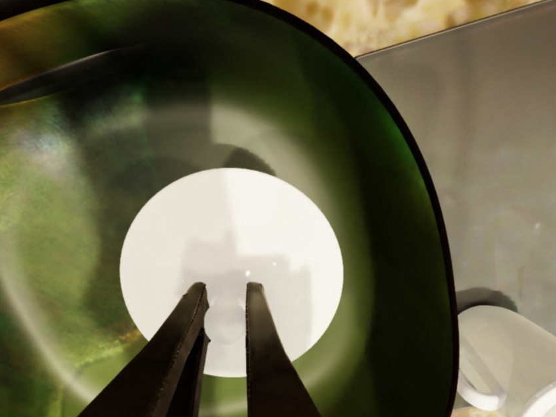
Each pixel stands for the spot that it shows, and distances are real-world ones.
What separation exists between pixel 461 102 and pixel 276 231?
0.233 m

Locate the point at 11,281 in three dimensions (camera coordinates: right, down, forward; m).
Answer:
(-0.217, 0.060, 0.209)

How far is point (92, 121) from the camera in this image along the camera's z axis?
18.5 cm

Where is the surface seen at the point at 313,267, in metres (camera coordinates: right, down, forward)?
(0.014, 0.024, 0.115)

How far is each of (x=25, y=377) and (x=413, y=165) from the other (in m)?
0.320

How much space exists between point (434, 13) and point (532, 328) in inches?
10.79

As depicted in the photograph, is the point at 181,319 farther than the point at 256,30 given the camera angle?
No

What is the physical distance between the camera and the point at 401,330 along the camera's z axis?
0.627 feet

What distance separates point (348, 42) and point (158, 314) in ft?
0.811

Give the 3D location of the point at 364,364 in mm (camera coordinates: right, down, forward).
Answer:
(67, 123, 223)

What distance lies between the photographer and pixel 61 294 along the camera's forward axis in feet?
0.713

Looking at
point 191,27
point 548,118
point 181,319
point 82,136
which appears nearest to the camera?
point 181,319

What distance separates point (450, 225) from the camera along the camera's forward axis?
0.915ft

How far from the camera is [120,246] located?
210mm

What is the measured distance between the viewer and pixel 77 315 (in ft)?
0.730

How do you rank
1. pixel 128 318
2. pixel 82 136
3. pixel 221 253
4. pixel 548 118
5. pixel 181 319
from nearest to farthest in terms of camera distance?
pixel 181 319 < pixel 221 253 < pixel 82 136 < pixel 128 318 < pixel 548 118

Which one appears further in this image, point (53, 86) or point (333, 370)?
point (333, 370)

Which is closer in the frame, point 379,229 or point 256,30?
point 256,30

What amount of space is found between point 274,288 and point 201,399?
0.216 metres

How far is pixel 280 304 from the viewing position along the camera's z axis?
4.31 inches

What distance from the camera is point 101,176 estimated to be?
0.197 meters

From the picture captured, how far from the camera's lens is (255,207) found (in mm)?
108

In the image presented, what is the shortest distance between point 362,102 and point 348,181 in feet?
0.249
